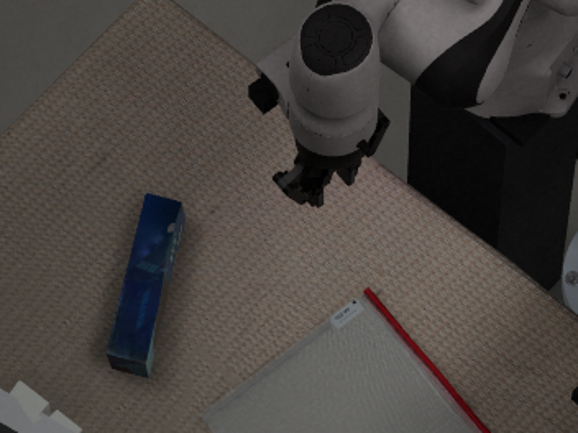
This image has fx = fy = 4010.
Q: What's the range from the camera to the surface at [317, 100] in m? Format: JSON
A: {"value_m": 3.81}
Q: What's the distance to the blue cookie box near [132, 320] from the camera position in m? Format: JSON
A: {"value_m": 4.29}
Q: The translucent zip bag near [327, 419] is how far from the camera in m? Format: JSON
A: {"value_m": 4.29}
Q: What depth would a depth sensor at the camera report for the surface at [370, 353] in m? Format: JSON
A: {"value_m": 4.32}
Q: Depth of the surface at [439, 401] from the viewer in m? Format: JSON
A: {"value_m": 4.29}
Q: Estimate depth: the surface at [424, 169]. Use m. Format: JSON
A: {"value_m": 4.67}
